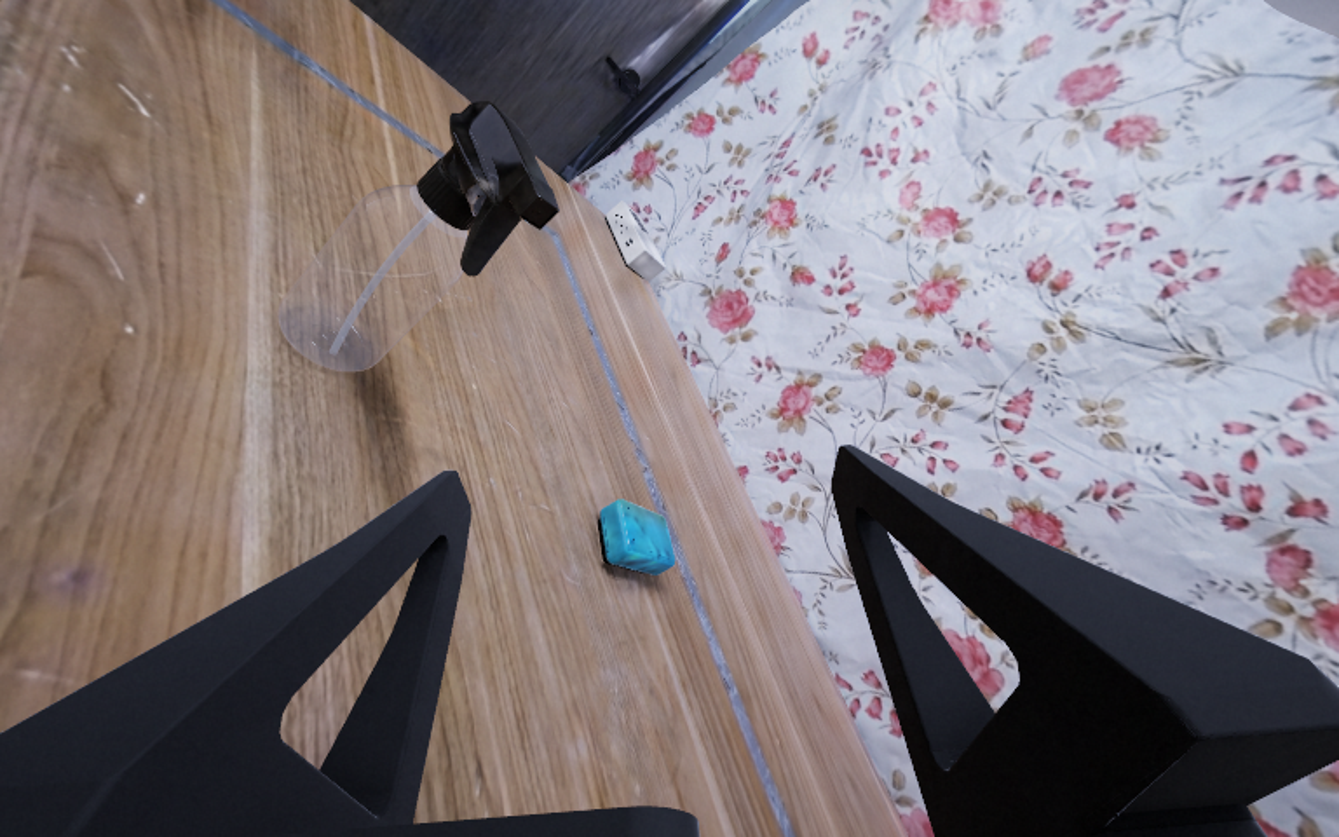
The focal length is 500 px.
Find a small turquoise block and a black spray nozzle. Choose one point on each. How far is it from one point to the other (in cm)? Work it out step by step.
Small turquoise block: at (618, 525), depth ~ 41.1 cm
Black spray nozzle: at (475, 197), depth ~ 24.2 cm
Difference across the image ~ 20.0 cm
Depth difference = 41.1 - 24.2 = 16.9 cm
Straight-line distance = sqrt(difference across the image**2 + depth difference**2) = sqrt(20.0**2 + 16.9**2) = 26.2 cm
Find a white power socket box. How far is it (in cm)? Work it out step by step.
Location: (638, 250)
Opposite edges: (615, 205), (651, 278)
Apparent size = sqrt((651 - 615)**2 + (278 - 205)**2) = 81 px
True size ~ 15.4 cm
Depth = focal length * true size / apparent size = 500 * 15.4 / 81 = 95.1 cm
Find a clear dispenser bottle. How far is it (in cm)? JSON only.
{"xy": [379, 267], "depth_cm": 25.9}
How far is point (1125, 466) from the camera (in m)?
0.567
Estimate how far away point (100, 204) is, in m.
0.252
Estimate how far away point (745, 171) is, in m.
0.944
